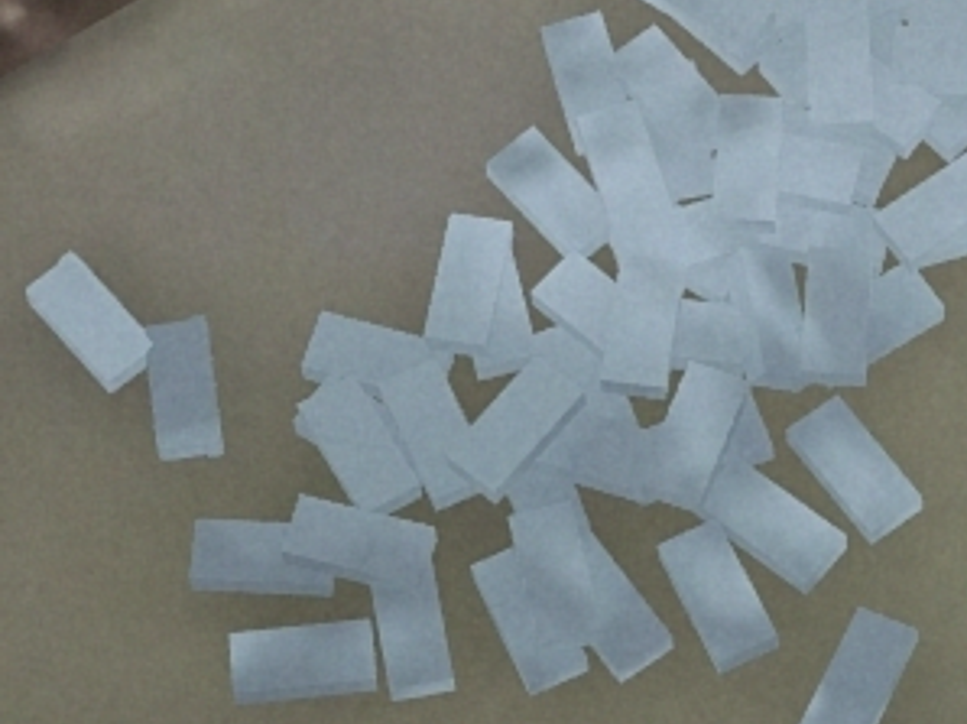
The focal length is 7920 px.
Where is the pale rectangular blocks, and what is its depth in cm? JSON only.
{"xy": [640, 336], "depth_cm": 76.7}
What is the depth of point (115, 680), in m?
0.759
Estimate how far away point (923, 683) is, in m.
0.759
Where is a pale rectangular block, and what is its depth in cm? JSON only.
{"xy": [420, 430], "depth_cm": 76.5}
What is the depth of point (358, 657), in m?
0.756
